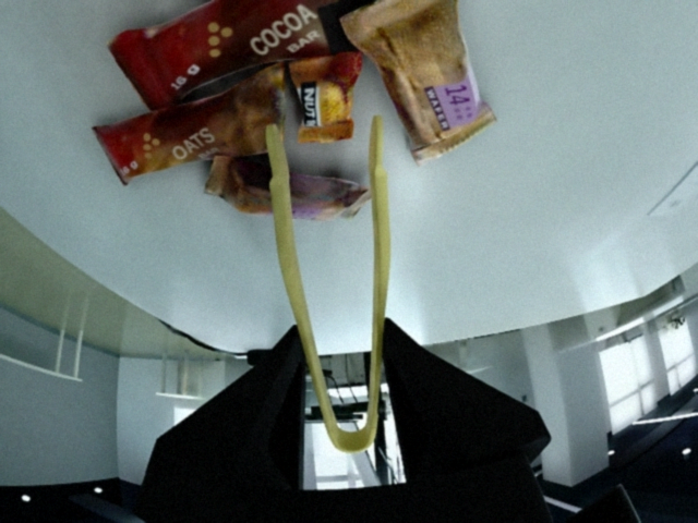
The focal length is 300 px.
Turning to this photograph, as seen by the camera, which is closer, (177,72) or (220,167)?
(177,72)

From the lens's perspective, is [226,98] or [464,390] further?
[226,98]

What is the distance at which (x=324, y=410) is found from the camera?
11.6 centimetres

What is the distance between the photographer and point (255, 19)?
6.6 centimetres

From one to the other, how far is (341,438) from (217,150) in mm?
146

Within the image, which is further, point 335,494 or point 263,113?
point 263,113

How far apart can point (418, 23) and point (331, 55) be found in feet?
0.103

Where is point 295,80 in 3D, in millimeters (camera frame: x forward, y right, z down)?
(92, -19, -64)

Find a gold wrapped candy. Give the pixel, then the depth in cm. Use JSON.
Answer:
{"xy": [319, 102], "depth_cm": 9.5}

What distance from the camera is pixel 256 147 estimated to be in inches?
4.73

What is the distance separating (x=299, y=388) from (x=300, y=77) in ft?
0.364

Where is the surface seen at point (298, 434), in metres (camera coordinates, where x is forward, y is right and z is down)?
(0.090, -0.017, 0.059)

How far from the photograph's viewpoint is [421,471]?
0.065m

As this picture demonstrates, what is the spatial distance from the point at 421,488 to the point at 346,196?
4.90 inches

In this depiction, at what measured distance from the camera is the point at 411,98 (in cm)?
9.4

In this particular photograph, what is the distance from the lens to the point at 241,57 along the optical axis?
0.078 m

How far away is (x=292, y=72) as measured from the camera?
0.090m

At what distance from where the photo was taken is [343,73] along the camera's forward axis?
9.3 centimetres
